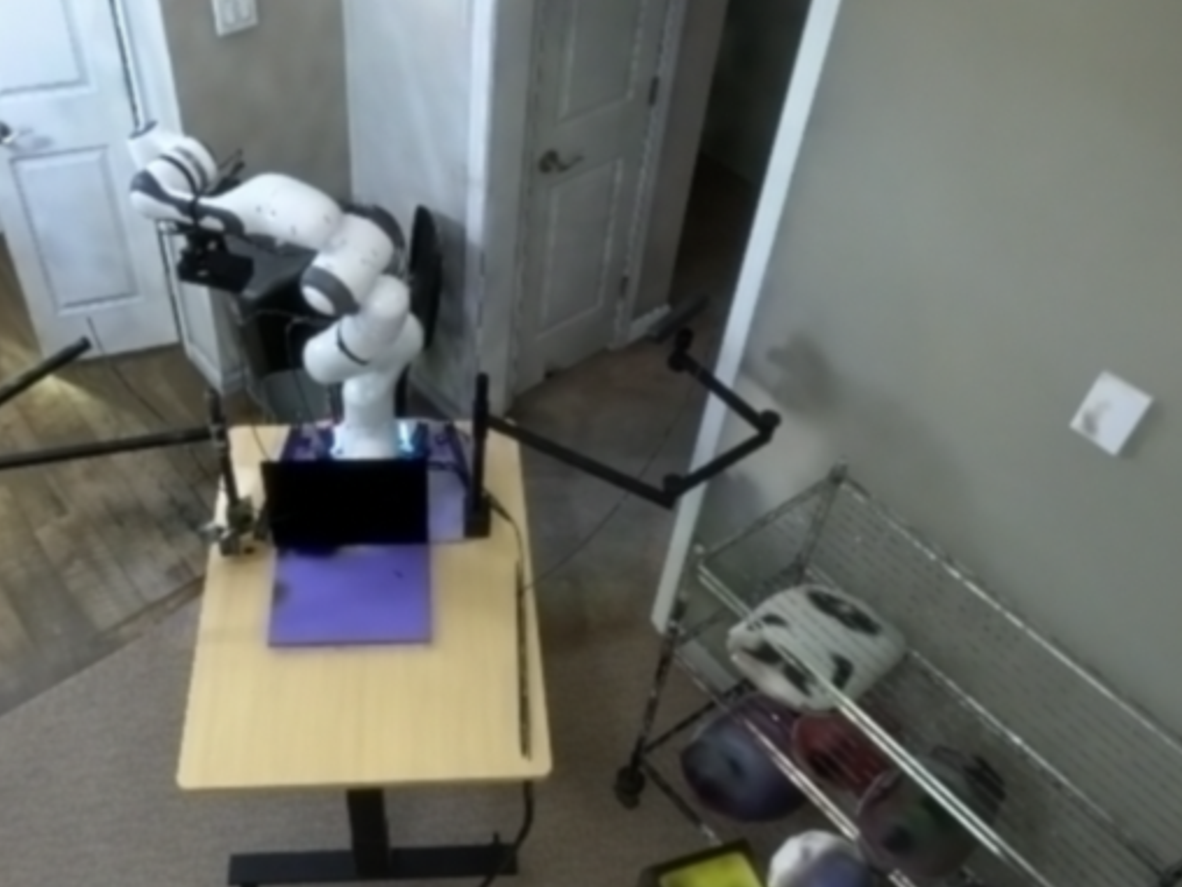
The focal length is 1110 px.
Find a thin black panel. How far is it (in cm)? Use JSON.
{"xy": [354, 527], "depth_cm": 235.3}
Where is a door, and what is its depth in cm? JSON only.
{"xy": [578, 257], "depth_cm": 350.7}
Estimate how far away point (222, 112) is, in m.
3.092
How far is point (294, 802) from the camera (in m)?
2.778
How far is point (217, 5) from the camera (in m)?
2.882
